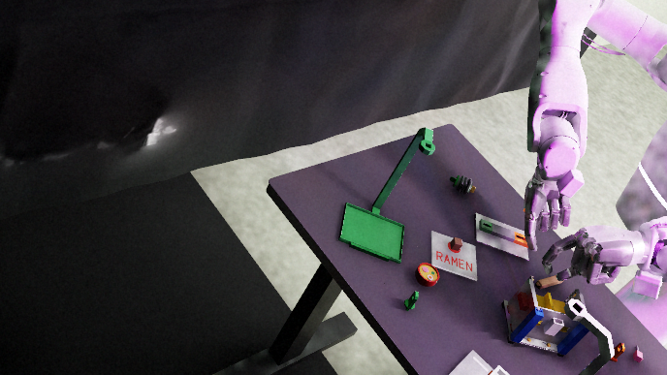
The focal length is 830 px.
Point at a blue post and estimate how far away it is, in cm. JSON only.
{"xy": [535, 317], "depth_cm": 155.4}
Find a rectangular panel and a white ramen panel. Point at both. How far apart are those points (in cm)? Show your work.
Rectangular panel: pixel (508, 240), depth ≈ 182.0 cm
White ramen panel: pixel (439, 251), depth ≈ 171.7 cm
Offset across the image ≈ 16.1 cm
Depth offset = 182.0 - 171.7 = 10.3 cm
Total distance = √(offset across the image² + depth offset²) = √(16.1² + 10.3²) = 19.1 cm
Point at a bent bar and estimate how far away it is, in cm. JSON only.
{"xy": [576, 308], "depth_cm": 132.7}
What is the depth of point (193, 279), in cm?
237.0
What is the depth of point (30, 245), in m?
2.236
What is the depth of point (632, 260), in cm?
144.9
